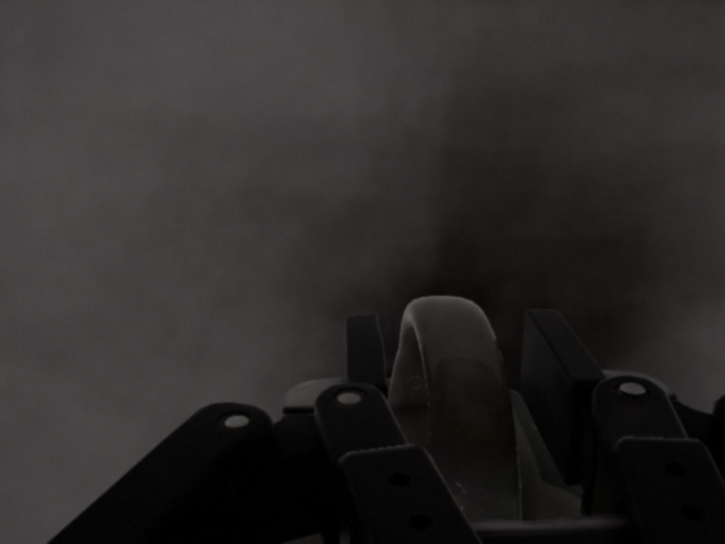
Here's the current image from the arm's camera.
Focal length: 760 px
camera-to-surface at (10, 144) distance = 0.192 metres
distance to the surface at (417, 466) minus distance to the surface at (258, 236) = -0.102 metres
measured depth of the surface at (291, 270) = 0.206 metres
